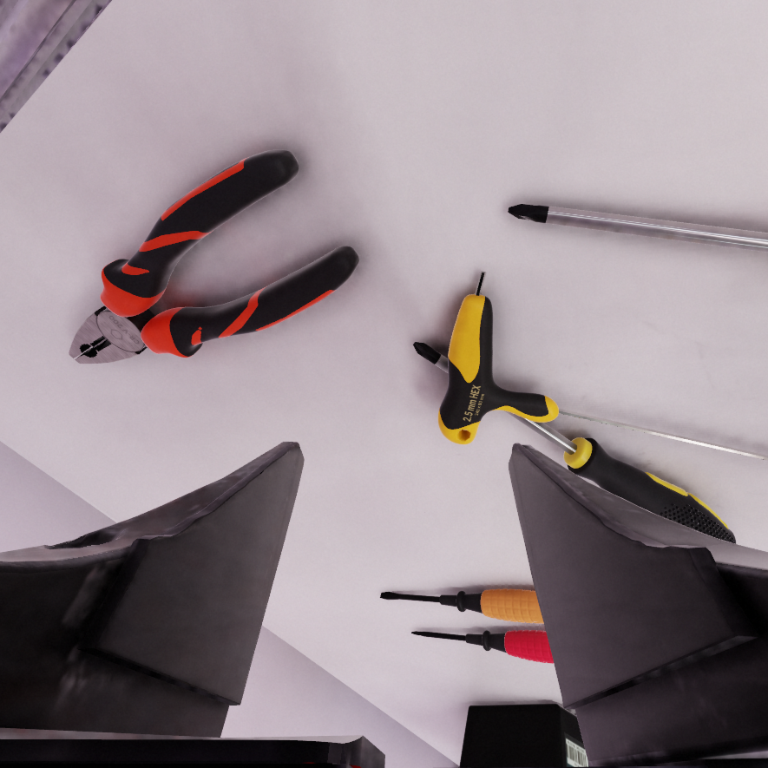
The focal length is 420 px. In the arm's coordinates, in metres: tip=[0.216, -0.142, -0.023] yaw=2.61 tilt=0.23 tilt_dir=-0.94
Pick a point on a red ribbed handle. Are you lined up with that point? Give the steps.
Red ribbed handle: pixel (515, 646)
Where the gripper would land: (442, 321)
Gap right in the picture ≈ 0.085 m
Gap up in the picture ≈ -0.326 m
Picture right, in the arm's axes = (cos(yaw), sin(yaw)) = (cos(2.61), sin(2.61)) = (-0.862, 0.507)
Picture up, in the arm's axes = (-sin(yaw), cos(yaw)) = (-0.507, -0.862)
Move = gap right · picture right + gap up · picture up = 0.085 · (-0.862, 0.507) + (-0.326) · (-0.507, -0.862) = (0.092, 0.324) m
New position = tip + move = (0.216, -0.142) + (0.092, 0.324) = (0.308, 0.182) m
Length of the move = √(0.092² + 0.324²) = 0.337 m
Lined up (within 0.02 m)? 0.337 ≥ 0.02, so no
